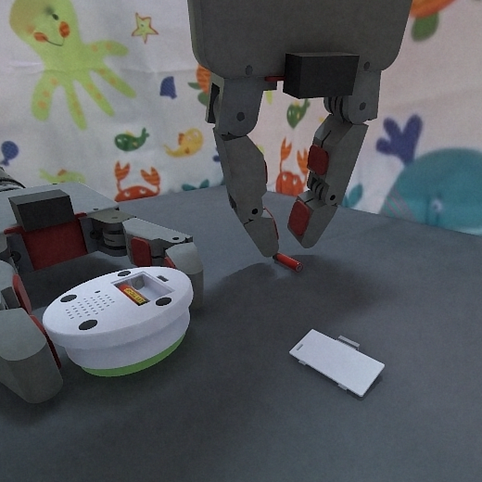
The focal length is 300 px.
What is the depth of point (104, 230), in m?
0.296
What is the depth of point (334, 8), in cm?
18.6
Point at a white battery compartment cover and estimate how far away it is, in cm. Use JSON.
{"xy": [362, 374], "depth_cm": 16.3}
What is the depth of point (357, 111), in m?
0.236
